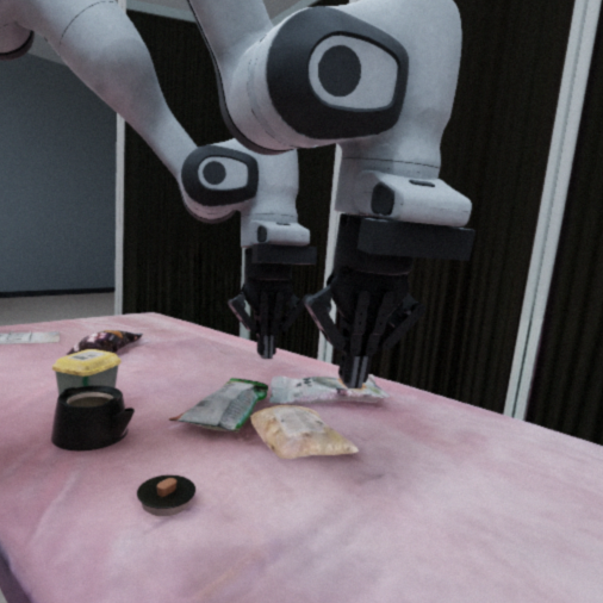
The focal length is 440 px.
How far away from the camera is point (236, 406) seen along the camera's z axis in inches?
25.56

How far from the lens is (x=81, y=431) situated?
1.742 ft

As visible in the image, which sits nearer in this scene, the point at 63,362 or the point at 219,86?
the point at 219,86

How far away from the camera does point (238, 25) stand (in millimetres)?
397

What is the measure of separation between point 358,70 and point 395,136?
6.5 cm

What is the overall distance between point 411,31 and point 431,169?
0.341ft

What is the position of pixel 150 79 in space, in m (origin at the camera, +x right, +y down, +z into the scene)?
(-0.224, -0.329, 0.648)

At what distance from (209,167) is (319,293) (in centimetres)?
30.1

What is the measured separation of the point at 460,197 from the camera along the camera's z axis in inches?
13.85

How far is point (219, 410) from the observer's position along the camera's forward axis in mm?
630

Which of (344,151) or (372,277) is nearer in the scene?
(344,151)

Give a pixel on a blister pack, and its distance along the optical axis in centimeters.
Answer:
(28,336), 98.6 centimeters

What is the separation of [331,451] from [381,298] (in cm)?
25.5

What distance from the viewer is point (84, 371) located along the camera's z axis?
63.2 centimetres

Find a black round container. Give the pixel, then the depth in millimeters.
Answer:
(74,430), 530 millimeters

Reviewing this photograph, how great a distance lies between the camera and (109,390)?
602 mm

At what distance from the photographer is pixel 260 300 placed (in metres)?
0.671

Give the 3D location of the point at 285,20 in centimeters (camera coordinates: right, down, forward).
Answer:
(-1.2, -19.7, 31.5)

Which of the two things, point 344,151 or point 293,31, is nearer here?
point 293,31
